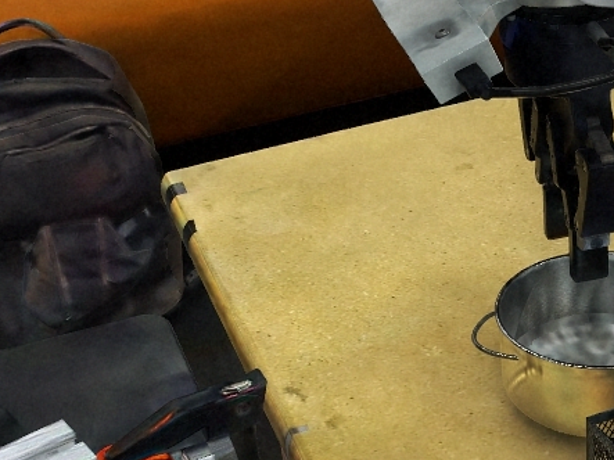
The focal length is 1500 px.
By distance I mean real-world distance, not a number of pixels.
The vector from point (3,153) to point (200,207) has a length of four feet.
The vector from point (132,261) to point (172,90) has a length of one foot.
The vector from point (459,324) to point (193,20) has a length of five feet.
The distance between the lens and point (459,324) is three feet.
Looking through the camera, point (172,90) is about eight feet away.
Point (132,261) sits seven feet from the camera.
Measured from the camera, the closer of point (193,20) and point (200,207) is point (200,207).
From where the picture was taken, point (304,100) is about eight feet away.
